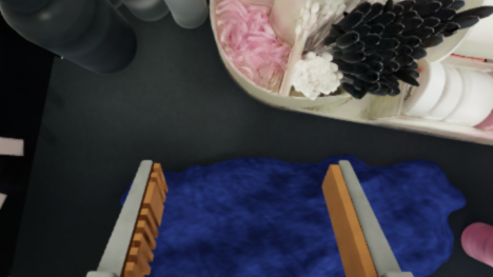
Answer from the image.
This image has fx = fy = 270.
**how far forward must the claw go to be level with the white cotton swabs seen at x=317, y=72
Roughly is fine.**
8 cm

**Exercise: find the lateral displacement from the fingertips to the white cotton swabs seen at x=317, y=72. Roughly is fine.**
right 4 cm

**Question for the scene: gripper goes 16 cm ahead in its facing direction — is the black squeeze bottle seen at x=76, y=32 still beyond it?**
no

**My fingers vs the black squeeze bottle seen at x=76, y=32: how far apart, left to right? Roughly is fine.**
left 11 cm

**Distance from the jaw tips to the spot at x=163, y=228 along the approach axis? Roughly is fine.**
4 cm

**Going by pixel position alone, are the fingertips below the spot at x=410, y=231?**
no

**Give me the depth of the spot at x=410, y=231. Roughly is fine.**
22 cm

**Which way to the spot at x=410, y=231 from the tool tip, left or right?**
right

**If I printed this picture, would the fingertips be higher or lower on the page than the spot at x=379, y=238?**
higher

